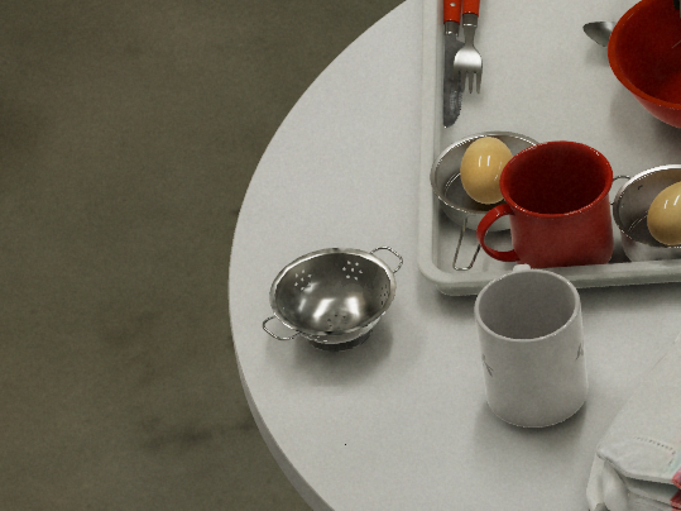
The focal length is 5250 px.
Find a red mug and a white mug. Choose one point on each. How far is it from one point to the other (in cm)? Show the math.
Red mug: at (560, 192), depth: about 423.7 cm
White mug: at (527, 369), depth: about 404.2 cm
Offset across the image: about 13.5 cm
Depth offset = 423.7 - 404.2 = 19.5 cm
Straight-line distance = sqrt(offset across the image^2 + depth offset^2) = sqrt(13.5^2 + 19.5^2) = 23.7 cm
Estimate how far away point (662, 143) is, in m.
4.32
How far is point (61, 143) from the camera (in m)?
5.47
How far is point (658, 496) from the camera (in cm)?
395.9
